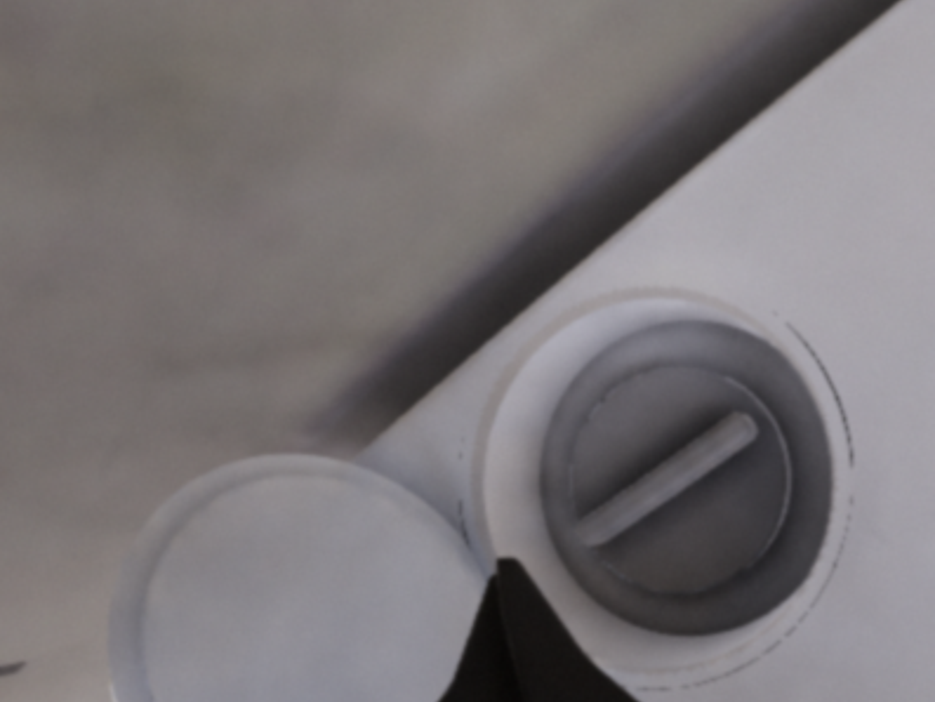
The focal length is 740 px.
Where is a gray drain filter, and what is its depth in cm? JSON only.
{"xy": [655, 486], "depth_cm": 19.5}
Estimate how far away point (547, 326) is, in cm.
20.3
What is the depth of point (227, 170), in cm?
14.1
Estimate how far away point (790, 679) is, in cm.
16.0
